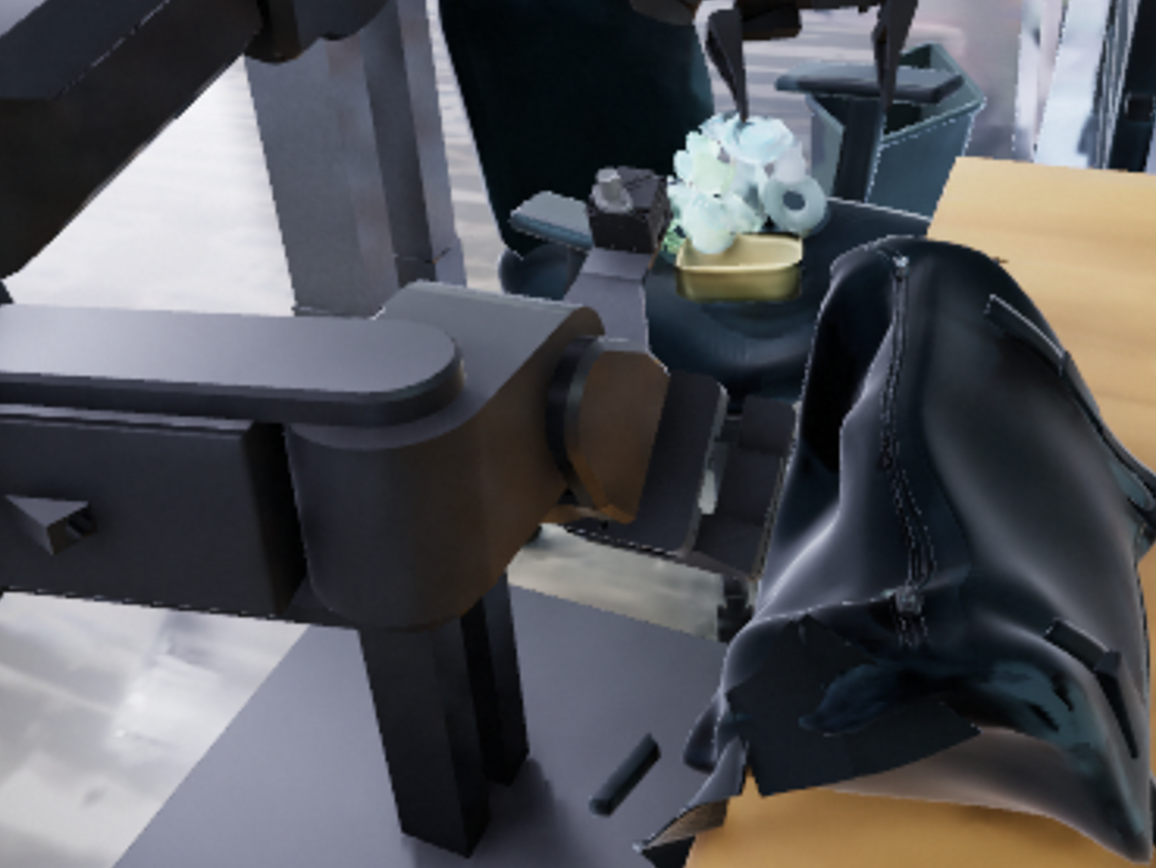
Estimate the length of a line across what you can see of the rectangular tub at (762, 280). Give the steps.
Physical span ~ 17.0 cm
Edge pixels: (674, 267), (801, 267)
Apparent span = 801 - 674 = 127 px
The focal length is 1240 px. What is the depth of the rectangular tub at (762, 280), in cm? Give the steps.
Distance = focal length * physical span / apparent span = 1240 * 17.0 / 127 = 166.0 cm
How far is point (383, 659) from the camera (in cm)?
114.0
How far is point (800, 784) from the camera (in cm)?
56.2
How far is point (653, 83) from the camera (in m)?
1.93
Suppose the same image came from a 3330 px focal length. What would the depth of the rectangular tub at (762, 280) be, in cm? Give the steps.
Distance = focal length * physical span / apparent span = 3330 * 17.0 / 127 = 445.7 cm
